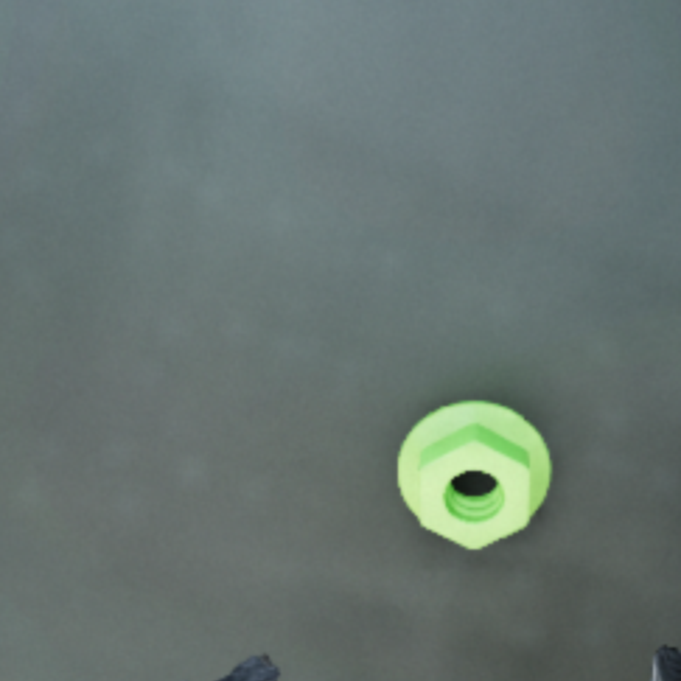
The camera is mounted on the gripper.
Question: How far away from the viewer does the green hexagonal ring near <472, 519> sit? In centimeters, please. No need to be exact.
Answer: ~16 centimeters

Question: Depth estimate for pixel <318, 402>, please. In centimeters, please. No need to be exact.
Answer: ~17 centimeters

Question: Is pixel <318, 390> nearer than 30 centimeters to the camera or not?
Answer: yes

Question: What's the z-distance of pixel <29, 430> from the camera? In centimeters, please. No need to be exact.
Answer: ~18 centimeters

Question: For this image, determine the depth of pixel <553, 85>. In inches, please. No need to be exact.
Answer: ~6 inches

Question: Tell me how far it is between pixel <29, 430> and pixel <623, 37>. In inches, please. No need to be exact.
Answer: ~6 inches

